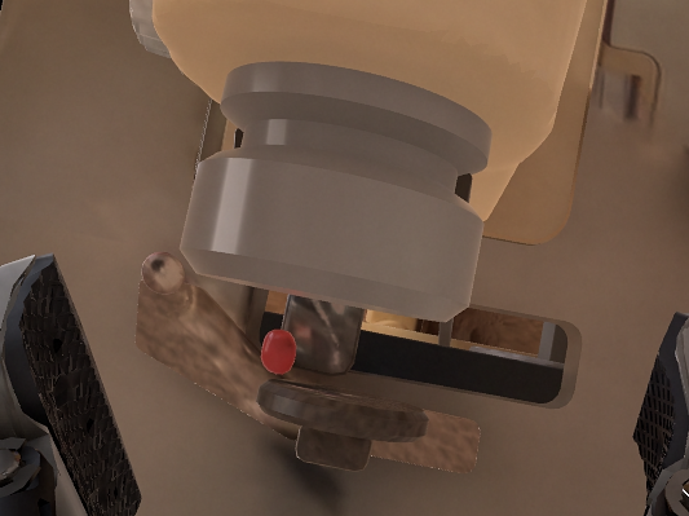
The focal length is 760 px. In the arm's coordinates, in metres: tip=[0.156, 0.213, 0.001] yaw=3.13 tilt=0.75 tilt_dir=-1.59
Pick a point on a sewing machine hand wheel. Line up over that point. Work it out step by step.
Sewing machine hand wheel: pixel (363, 216)
Where the gripper would land: (382, 303)
Gap right in the image ≈ -0.003 m
Gap up in the image ≈ 0.018 m
Image right, in the arm's axes = (cos(yaw), sin(yaw)) = (cos(3.13), sin(3.13)) = (-1.000, 0.012)
Image up, in the arm's axes = (-sin(yaw), cos(yaw)) = (-0.012, -1.000)
Move = gap right * image right + gap up * image up = -0.003 * (-1.000, 0.012) + 0.018 * (-0.012, -1.000) = (0.003, -0.018) m
New position = tip + move = (0.156, 0.213) + (0.003, -0.018) = (0.159, 0.195) m
Distance to move = sqrt(0.003^2 + (-0.018)^2) = 0.018 m
Already lined up (within 0.02 m)? 0.018 < 0.02, so yes
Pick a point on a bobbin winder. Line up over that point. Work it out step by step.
Bobbin winder: pixel (171, 317)
Where the gripper would land: (382, 303)
Gap right in the image ≈ -0.105 m
Gap up in the image ≈ 0.000 m
Image right, in the arm's axes = (cos(yaw), sin(yaw)) = (cos(3.13), sin(3.13)) = (-1.000, 0.012)
Image up, in the arm's axes = (-sin(yaw), cos(yaw)) = (-0.012, -1.000)
Move = gap right * image right + gap up * image up = -0.105 * (-1.000, 0.012) + 0.000 * (-0.012, -1.000) = (0.105, -0.001) m
New position = tip + move = (0.156, 0.213) + (0.105, -0.001) = (0.261, 0.212) m
Distance to move = sqrt(0.105^2 + (-0.001)^2) = 0.105 m
Already lined up (within 0.02 m)? 0.105 >= 0.02, so no
